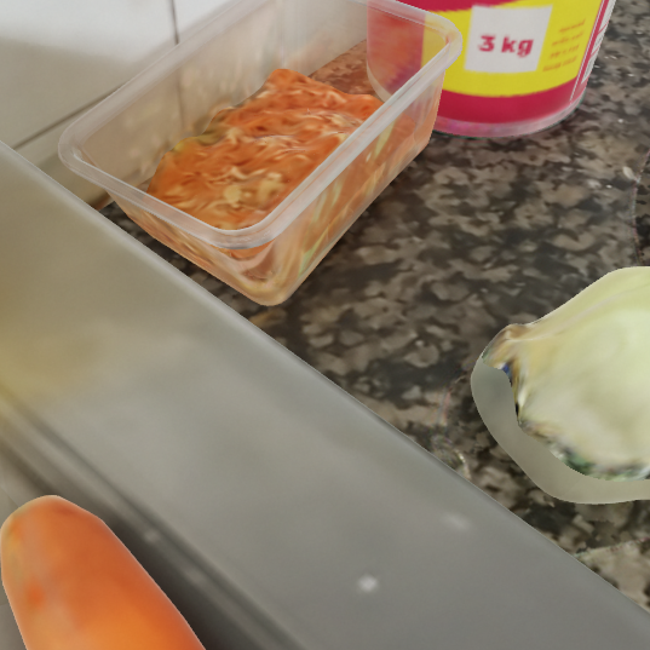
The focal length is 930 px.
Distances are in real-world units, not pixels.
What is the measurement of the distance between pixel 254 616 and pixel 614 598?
81mm

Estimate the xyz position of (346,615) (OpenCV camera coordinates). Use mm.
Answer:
(5, 65, 211)

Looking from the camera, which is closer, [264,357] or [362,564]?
[362,564]

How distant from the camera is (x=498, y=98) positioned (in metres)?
0.576

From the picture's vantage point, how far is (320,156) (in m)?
0.528

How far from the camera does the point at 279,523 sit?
0.225 m

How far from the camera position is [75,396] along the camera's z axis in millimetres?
247

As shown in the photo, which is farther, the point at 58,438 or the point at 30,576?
the point at 58,438

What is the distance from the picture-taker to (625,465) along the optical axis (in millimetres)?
377

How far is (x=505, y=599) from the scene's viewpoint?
215mm

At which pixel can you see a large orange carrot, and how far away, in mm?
[88, 637], 184 mm

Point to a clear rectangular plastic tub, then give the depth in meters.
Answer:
[364, 22], 0.559 meters

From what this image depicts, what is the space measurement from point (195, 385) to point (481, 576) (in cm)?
8.8

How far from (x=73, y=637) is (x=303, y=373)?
0.312 ft

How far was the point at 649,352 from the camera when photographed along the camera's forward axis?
0.382m

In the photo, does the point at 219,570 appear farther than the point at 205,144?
No

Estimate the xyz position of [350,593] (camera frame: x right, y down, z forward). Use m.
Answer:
(0.006, 0.061, 0.214)

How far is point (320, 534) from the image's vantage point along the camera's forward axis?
223 mm

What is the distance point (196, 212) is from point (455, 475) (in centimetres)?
31.4
